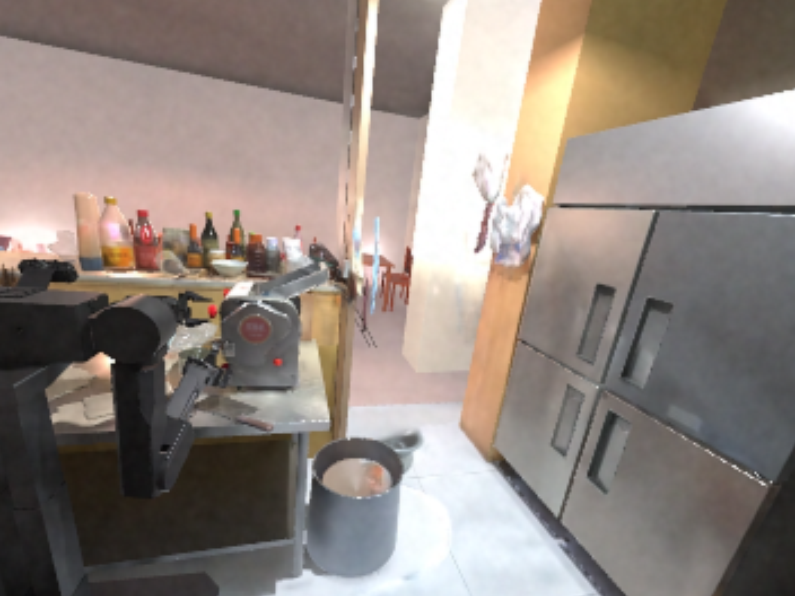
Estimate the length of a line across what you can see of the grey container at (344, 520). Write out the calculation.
True size ≈ 38.3 cm
Opposite edges: (309, 503), (399, 512)
Size in pixels = √((399 - 309)² + (512 - 503)²) = 90 px
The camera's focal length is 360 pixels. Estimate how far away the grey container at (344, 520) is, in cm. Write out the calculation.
Depth = focal length · true size / size in pixels = 360 · 38.3 / 90 = 153.2 cm
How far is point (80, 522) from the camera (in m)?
1.423
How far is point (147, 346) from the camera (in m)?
0.732
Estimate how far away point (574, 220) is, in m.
1.700
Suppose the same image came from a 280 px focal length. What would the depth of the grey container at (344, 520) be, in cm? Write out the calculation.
Depth = focal length · true size / size in pixels = 280 · 38.3 / 90 = 119.2 cm
